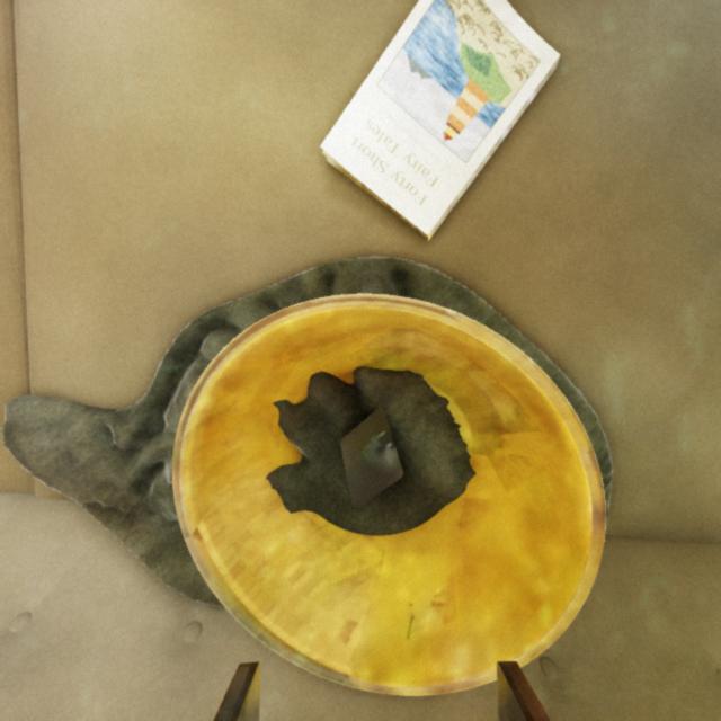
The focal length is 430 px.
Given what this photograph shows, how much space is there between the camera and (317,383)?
36.5 cm

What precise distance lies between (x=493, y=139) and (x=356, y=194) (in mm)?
134

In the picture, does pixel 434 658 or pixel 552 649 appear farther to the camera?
pixel 552 649

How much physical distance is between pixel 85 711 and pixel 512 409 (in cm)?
39.3

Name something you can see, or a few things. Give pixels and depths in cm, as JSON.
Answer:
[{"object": "yellow-orange bowl", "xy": [340, 630], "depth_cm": 34.0}, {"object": "white book", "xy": [447, 80], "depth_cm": 37.7}]

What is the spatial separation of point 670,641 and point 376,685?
0.967 ft

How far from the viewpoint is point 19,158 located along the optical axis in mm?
434

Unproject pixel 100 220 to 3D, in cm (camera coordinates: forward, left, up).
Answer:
(42.0, 25.6, 13.8)

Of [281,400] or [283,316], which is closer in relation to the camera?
[283,316]

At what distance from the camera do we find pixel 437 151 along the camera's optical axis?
388 mm

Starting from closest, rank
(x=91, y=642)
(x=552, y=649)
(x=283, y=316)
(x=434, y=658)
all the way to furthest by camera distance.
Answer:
(x=283, y=316) < (x=434, y=658) < (x=91, y=642) < (x=552, y=649)

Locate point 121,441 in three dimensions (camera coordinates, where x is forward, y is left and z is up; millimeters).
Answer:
(421, 237, -80)

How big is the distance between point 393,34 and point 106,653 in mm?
599

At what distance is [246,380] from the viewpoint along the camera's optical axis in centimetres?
32.5

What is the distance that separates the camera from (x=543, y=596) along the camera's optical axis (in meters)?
0.28

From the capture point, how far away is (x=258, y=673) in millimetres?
151

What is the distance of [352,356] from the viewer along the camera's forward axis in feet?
1.18

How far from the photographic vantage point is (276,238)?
0.42 metres
